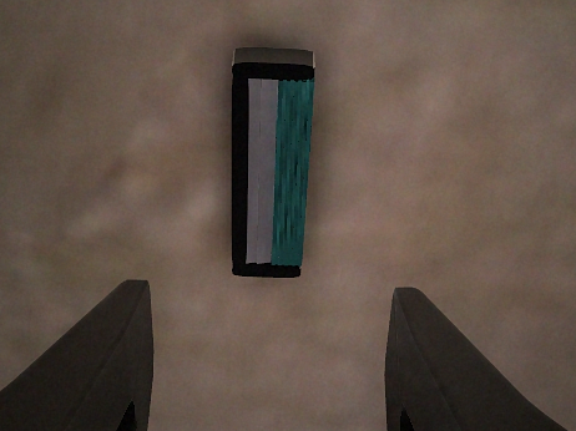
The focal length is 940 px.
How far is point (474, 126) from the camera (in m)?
0.14
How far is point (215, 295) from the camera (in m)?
0.16
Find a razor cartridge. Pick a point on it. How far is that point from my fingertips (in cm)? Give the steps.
Where the fingertips would meet: pixel (270, 322), depth ≈ 11.7 cm
Razor cartridge: pixel (274, 252), depth ≈ 14.5 cm
Ahead = object depth − fingertip depth = 14.5 − 11.7 = 2.8 cm
Right of the fingertips ≈ 0.0 cm
Down from the fingertips ≈ -0.7 cm
Straight-line distance = √(ahead² + right² + down²) = √(2.8² + 0.0² + (-0.7)²) = 2.9 cm
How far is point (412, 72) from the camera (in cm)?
12.9
